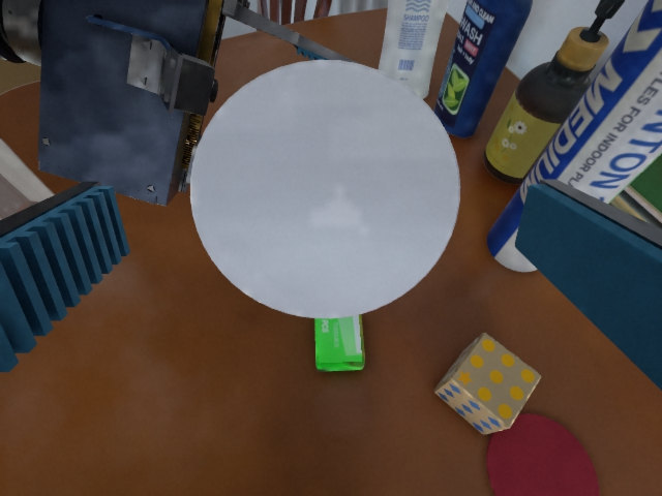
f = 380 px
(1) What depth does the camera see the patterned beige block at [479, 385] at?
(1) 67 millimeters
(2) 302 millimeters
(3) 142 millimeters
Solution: 2
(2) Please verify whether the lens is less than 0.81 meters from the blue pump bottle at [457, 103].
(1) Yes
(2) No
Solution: 1
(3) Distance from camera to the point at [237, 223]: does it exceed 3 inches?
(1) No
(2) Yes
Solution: 2
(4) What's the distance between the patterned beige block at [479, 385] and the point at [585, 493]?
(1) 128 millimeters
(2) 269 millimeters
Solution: 1
